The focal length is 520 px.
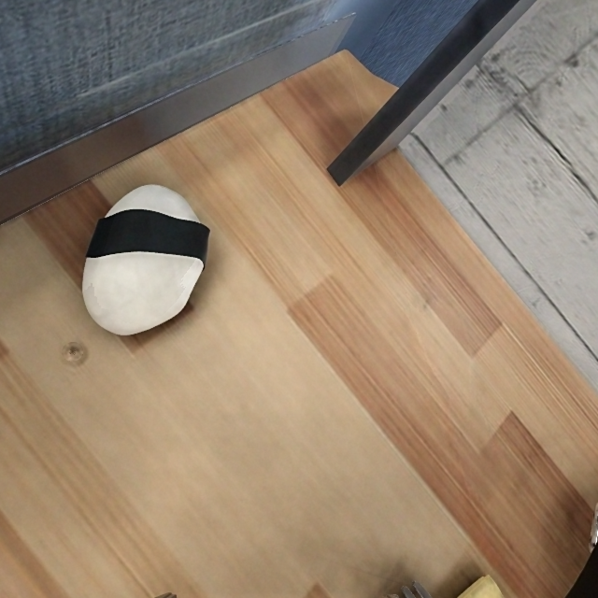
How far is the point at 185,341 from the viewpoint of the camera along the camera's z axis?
0.20m

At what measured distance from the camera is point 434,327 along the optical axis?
24.3cm

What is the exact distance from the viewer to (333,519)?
19.9 cm

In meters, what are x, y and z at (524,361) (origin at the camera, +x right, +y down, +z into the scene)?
(0.112, 0.031, 0.257)

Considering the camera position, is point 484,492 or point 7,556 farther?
point 484,492

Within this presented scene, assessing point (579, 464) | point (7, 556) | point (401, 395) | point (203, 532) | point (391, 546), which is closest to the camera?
point (7, 556)

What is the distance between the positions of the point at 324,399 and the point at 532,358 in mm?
117

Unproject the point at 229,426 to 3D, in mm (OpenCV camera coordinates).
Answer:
(-26, 48, 195)

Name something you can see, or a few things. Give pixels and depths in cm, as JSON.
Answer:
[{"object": "white oval toy", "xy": [164, 253], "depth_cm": 17.2}]

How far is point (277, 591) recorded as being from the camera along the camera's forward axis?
18.3cm

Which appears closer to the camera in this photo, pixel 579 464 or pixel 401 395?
pixel 401 395

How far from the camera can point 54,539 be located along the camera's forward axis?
16.4cm

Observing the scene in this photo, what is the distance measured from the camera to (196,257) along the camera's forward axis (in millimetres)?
181

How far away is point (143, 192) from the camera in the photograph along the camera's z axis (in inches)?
7.09

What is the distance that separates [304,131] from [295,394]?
127mm

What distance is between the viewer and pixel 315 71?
264mm

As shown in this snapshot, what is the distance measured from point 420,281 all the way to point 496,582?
13.3 cm

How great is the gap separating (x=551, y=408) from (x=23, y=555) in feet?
0.76
